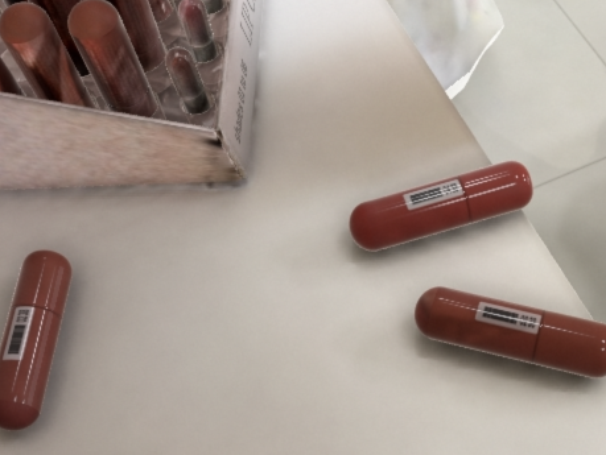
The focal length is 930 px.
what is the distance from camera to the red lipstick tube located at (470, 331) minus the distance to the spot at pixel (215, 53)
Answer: About -9.7 cm.
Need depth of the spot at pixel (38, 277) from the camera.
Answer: About 39.4 cm.
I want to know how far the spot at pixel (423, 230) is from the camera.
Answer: About 38.8 cm.
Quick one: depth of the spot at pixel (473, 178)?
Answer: About 38.8 cm.
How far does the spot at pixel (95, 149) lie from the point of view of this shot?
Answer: About 42.0 cm.
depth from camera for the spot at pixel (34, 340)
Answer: About 38.0 cm.
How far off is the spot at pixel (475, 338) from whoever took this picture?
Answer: About 35.4 cm.
